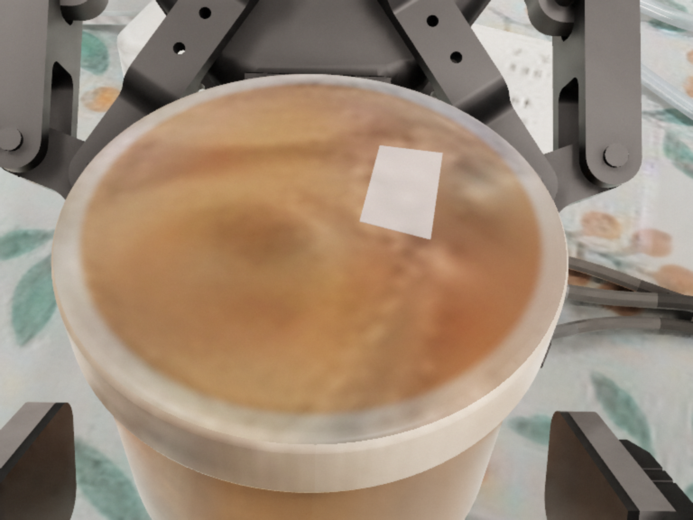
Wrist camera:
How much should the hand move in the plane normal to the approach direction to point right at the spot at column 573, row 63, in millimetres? You'd move 58 mm to the right and 70 mm up.
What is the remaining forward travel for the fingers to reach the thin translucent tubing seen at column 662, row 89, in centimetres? It's 28.1 cm.
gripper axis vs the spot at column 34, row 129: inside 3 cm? no
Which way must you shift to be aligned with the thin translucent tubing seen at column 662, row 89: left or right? The answer is right.
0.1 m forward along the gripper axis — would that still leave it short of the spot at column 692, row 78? yes
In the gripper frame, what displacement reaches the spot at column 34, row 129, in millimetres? The TCP reaches the spot at column 34, row 129 after a tool-frame translation of 57 mm to the left, 56 mm up and 29 mm forward.
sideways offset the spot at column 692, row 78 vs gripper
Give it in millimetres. Looks like 201 mm to the right.
